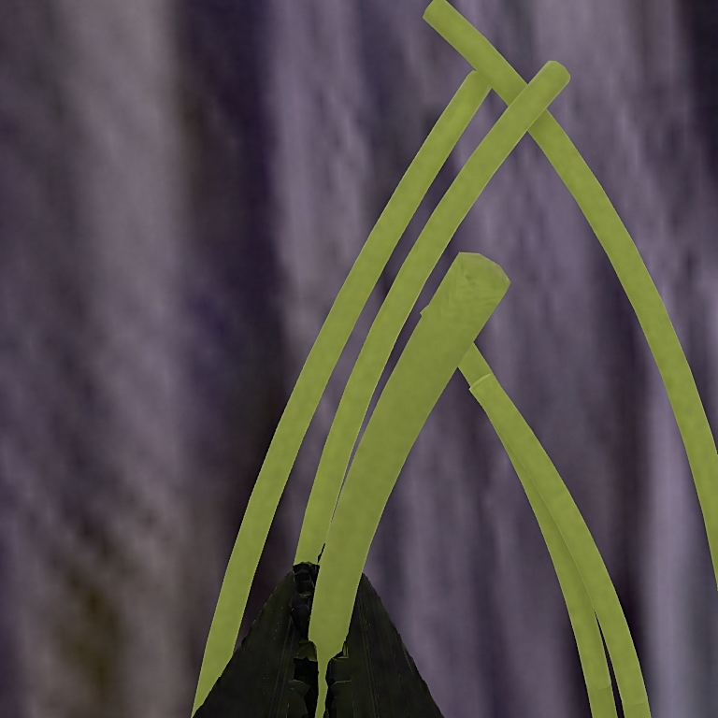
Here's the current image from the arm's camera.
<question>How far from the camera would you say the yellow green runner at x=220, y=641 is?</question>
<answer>4.1 inches.</answer>
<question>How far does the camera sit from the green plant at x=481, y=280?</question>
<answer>1.9 inches.</answer>
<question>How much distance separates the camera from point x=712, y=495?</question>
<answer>4.0 inches.</answer>
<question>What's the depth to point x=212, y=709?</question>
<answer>2.5 inches.</answer>
